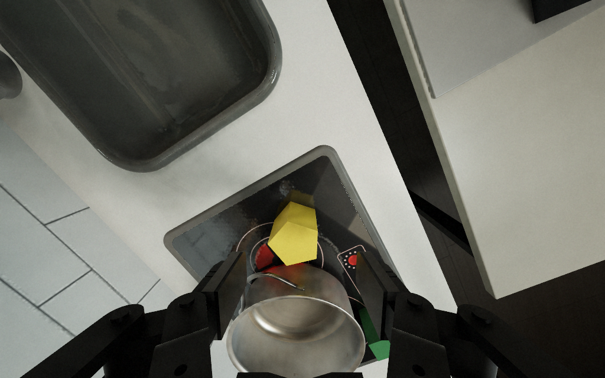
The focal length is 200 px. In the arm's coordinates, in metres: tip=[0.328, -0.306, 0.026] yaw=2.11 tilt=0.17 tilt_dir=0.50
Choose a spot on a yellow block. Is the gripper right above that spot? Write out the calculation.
Yellow block: pixel (298, 238)
Where the gripper would land: (301, 232)
Error right in the picture ≈ -0.003 m
Error up in the picture ≈ -0.004 m
Picture right, in the arm's axes = (cos(yaw), sin(yaw)) = (cos(2.11), sin(2.11)) = (-0.513, 0.858)
Picture up, in the arm's axes = (-sin(yaw), cos(yaw)) = (-0.858, -0.513)
Move = error right · picture right + error up · picture up = -0.003 · (-0.513, 0.858) + (-0.004) · (-0.858, -0.513) = (0.005, -0.001) m
Goal = tip + move = (0.328, -0.306) + (0.005, -0.001) = (0.333, -0.307) m
Length of the move = √(0.005² + (-0.001)²) = 0.005 m
Lined up (within 0.02 m)? 0.005 < 0.02, so yes
